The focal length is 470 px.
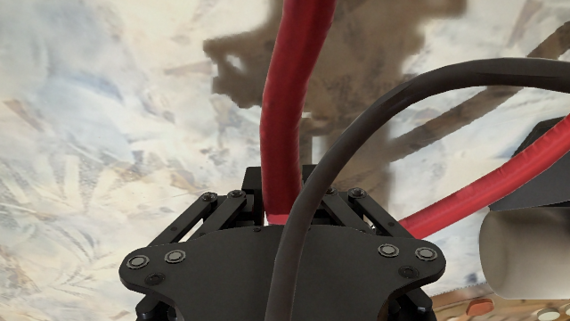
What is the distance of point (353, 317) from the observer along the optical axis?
11.0 cm

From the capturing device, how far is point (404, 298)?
143 millimetres

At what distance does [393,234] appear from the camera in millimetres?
144

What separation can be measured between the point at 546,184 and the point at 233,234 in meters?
0.18

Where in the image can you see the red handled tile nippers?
(289, 102)

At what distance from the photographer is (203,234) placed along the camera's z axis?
14.6 cm

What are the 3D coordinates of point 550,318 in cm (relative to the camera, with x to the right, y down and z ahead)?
(20.4, 12.1, 36.0)

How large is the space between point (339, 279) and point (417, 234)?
92 mm

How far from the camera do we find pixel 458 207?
0.19 metres

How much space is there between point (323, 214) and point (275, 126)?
39mm

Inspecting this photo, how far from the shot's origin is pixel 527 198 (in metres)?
0.25

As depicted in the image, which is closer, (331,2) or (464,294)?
(331,2)

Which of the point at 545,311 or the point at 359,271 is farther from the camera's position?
the point at 545,311

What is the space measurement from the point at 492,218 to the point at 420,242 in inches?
6.49

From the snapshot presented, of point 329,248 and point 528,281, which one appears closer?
point 329,248

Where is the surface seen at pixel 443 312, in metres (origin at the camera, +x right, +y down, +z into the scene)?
(0.122, 0.117, 0.361)

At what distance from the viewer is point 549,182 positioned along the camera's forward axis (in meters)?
0.24

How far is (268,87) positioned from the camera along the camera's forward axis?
138 millimetres
